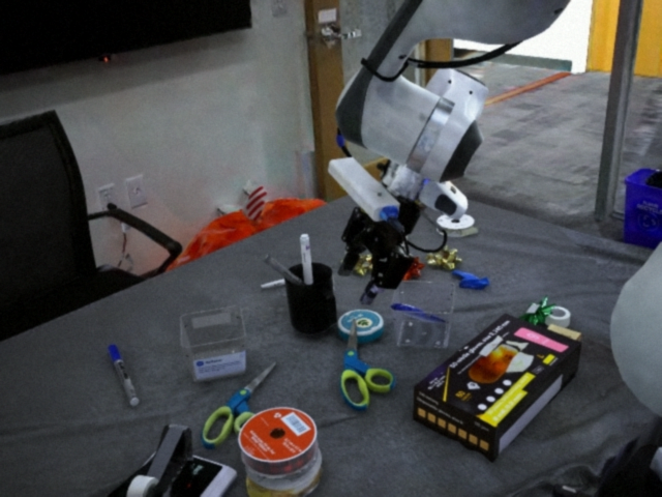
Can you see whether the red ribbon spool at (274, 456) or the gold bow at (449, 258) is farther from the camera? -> gold bow
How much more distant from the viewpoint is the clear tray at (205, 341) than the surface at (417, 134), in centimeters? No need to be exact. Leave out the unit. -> 33
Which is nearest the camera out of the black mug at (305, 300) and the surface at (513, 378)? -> surface at (513, 378)
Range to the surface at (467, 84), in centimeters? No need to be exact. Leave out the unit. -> 86
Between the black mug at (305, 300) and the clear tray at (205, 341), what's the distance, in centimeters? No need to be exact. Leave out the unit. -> 18
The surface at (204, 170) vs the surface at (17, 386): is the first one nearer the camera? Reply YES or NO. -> NO
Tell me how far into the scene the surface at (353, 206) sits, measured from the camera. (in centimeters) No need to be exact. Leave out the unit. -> 167
